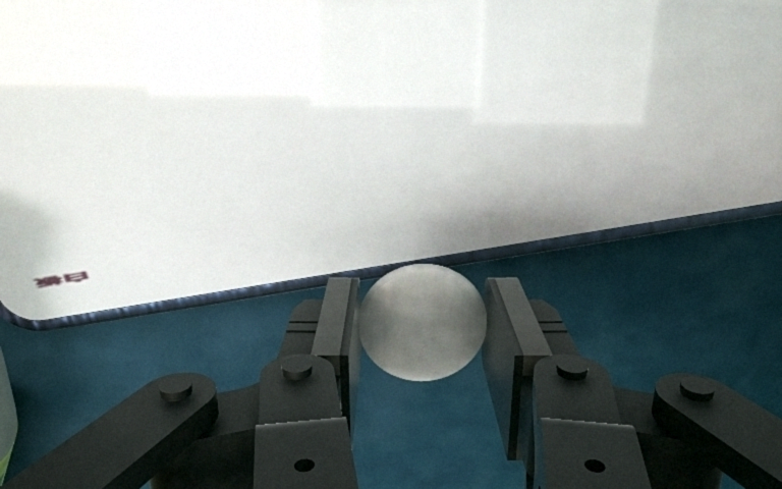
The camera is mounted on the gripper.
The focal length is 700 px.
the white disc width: 28 mm
